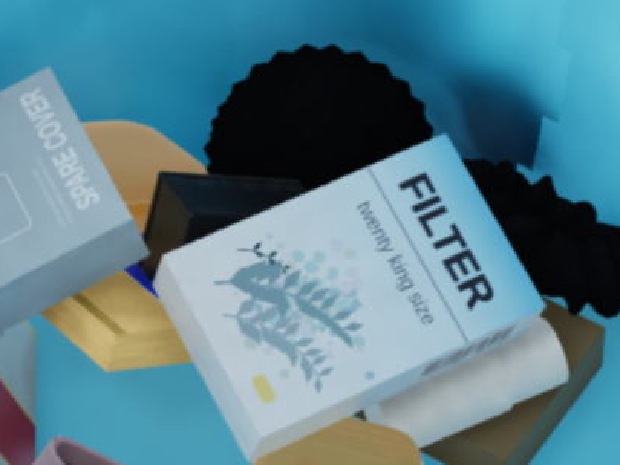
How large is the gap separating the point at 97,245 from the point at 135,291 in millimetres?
29

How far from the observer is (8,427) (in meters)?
0.738

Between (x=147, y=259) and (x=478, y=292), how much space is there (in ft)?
0.315

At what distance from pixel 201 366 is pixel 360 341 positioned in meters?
0.043

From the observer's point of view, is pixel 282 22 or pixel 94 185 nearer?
pixel 94 185

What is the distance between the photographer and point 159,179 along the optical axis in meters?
0.736

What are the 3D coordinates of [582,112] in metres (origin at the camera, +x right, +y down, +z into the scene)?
(0.079, -0.035, 0.774)

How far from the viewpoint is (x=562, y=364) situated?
28.76 inches

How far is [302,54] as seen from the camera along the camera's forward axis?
30.74 inches

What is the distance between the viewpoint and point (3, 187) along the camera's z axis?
0.719 m

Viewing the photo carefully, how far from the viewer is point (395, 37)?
792mm

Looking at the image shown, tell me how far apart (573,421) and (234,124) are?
129 mm

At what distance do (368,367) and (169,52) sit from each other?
0.144 metres

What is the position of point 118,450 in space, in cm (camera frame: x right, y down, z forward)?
(-5.5, 6.3, 76.0)

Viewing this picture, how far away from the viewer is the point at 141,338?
71.0cm

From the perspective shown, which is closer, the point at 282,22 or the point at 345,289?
the point at 345,289

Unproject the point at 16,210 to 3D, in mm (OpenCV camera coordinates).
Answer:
(-79, -6, 714)

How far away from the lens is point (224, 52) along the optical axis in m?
0.797

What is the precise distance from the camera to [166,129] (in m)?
0.808

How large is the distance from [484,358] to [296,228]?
0.066 metres
